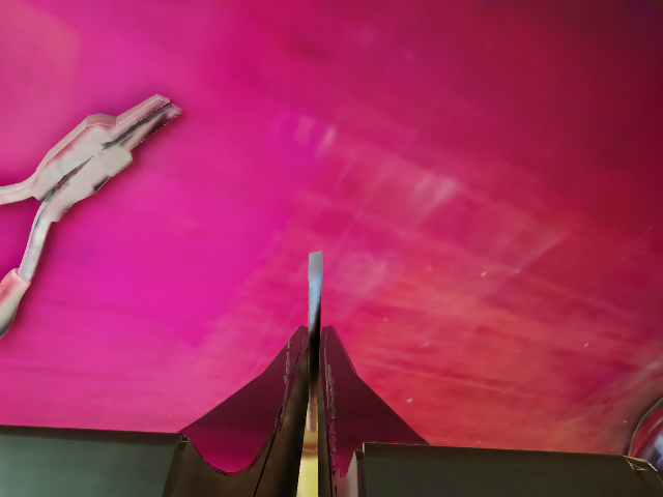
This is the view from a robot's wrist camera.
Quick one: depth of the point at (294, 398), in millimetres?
~110 mm
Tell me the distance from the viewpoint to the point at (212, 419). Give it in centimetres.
~8.9 cm
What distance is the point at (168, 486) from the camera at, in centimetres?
~3.6 cm
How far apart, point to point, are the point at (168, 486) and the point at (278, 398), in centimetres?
~6.4 cm
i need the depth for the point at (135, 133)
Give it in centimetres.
~18.4 cm
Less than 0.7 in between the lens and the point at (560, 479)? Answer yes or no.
No
